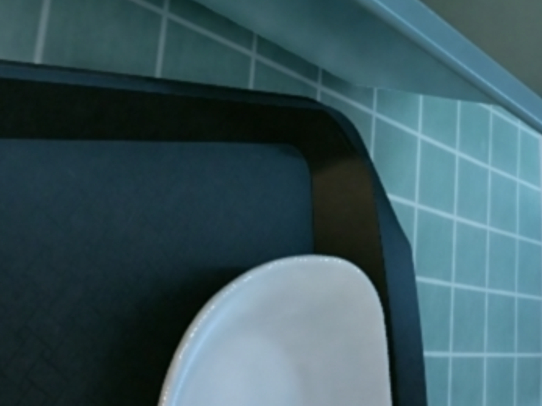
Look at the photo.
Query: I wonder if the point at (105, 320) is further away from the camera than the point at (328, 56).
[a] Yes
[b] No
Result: b
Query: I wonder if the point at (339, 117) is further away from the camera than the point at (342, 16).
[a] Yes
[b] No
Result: a
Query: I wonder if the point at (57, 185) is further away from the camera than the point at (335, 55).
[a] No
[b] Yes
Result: a
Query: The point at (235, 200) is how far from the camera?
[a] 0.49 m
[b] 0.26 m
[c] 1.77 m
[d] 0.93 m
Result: b
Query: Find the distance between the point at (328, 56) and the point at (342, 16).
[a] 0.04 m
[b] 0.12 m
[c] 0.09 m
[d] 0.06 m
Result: d
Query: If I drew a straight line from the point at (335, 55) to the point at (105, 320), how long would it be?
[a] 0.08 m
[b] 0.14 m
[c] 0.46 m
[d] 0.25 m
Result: b
